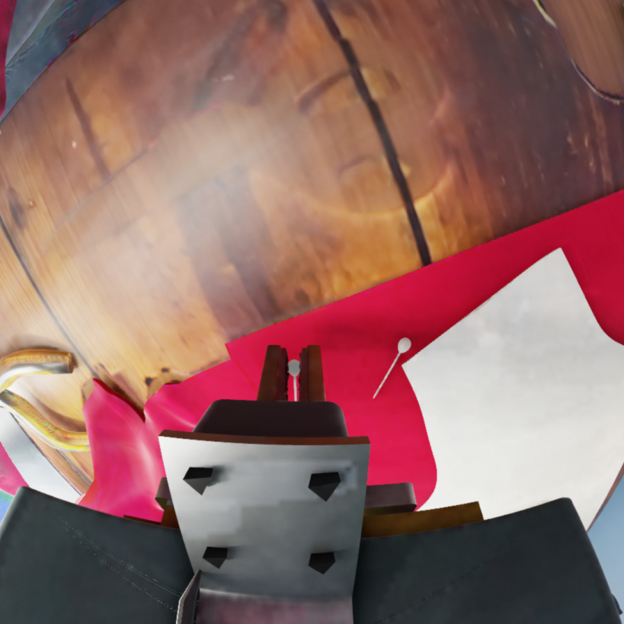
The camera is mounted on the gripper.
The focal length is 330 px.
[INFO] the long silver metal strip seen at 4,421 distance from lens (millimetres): 185
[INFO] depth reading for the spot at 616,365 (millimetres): 153
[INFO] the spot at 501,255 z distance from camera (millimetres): 130
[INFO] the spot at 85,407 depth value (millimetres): 178
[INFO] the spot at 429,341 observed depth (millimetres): 153
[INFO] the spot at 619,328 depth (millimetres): 143
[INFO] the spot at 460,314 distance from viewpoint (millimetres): 145
